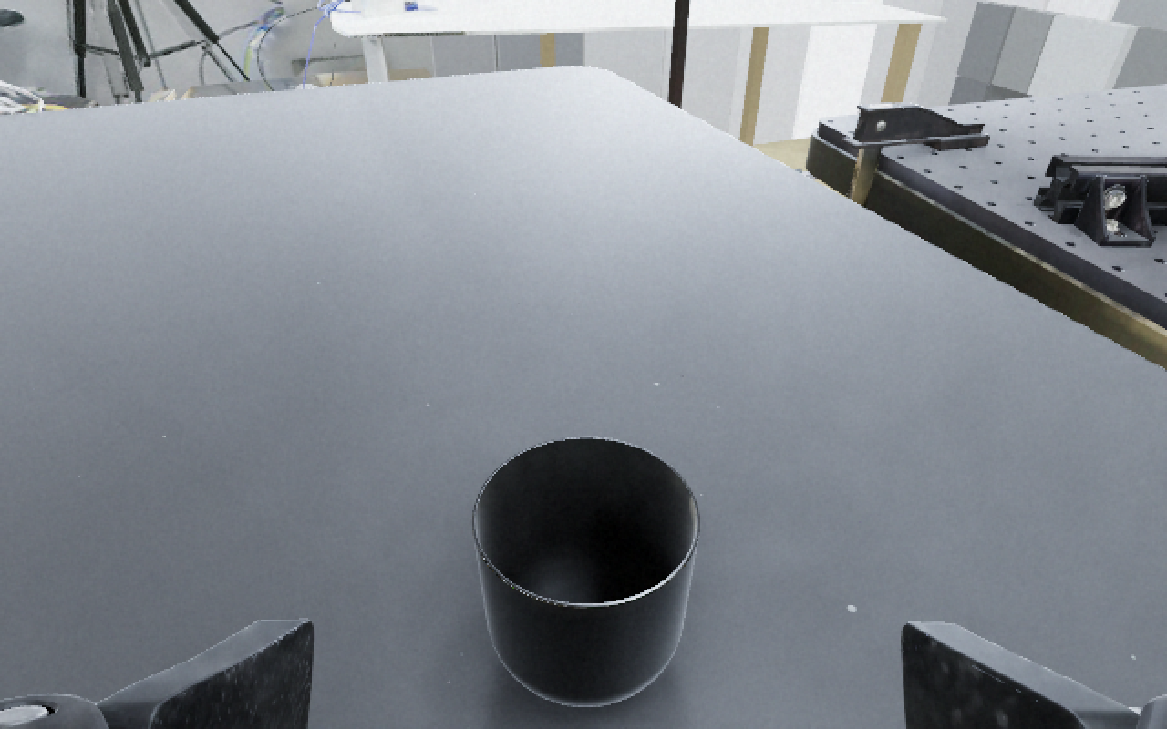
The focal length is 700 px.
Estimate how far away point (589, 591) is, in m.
0.207
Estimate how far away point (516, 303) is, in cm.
35.3
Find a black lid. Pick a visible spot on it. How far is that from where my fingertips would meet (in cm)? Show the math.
Where the fingertips would meet: pixel (600, 660), depth ≈ 11.3 cm
Black lid: pixel (629, 520), depth ≈ 19.9 cm
Forward = object depth − fingertip depth = 19.9 − 11.3 = 8.6 cm
Right of the fingertips ≈ 1.0 cm
Down from the fingertips ≈ -0.3 cm
Total distance = √(forward² + right² + down²) = √(8.6² + 1.0² + (-0.3)²) = 8.7 cm
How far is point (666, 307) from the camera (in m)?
0.350
